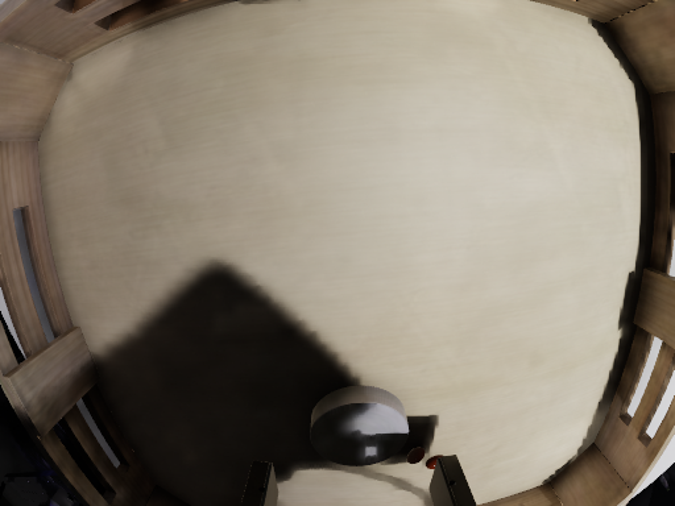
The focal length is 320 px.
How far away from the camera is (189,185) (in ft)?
0.32

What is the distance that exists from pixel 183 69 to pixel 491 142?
10.8 centimetres

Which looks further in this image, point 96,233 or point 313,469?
point 313,469

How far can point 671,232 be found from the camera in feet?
0.30

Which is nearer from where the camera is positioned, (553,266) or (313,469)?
(553,266)

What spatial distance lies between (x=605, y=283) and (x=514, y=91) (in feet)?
0.30

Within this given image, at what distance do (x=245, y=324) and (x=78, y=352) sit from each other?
88mm

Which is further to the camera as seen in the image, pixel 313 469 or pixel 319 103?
pixel 313 469

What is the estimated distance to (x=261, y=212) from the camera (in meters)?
0.10

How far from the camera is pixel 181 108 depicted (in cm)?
9.2

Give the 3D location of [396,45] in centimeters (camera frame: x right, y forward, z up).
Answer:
(1.9, 8.7, 6.7)

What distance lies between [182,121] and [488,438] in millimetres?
188

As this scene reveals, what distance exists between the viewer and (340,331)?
11.1 centimetres

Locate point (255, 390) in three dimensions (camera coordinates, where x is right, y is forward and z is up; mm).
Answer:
(-33, 118, -56)

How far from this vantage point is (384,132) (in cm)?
9.4

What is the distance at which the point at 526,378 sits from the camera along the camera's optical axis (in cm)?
11.7

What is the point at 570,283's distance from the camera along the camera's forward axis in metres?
0.11
